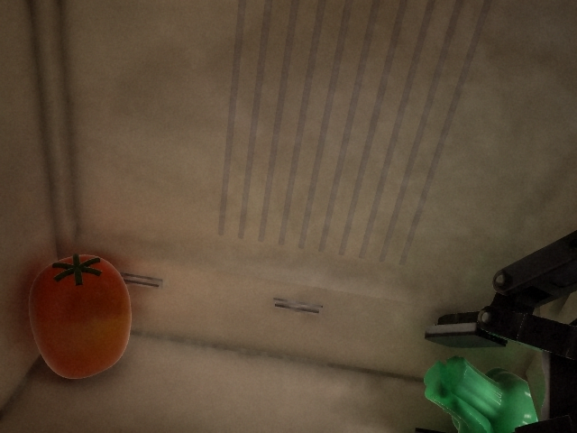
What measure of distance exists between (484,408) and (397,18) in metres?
0.190

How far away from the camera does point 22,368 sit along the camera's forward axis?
0.865 ft

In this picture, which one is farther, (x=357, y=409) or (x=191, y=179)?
(x=357, y=409)

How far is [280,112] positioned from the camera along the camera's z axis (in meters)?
0.235

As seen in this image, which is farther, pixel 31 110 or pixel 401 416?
pixel 401 416

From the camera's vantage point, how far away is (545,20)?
0.673ft

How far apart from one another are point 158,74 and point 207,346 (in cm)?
16.1

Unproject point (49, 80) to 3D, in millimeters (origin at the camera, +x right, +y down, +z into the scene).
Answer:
(-109, -62, 230)

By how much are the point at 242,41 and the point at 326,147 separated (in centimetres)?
6.1

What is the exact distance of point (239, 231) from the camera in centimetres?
27.0

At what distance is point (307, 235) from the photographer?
0.268m

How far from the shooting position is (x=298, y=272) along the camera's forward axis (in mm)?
277

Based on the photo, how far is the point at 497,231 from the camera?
256 mm

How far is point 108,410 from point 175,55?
0.179 m

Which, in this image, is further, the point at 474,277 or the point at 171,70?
the point at 474,277

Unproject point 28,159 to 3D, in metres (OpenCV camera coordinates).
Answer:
(-0.121, -0.027, 0.234)

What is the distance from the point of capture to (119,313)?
25.7 cm
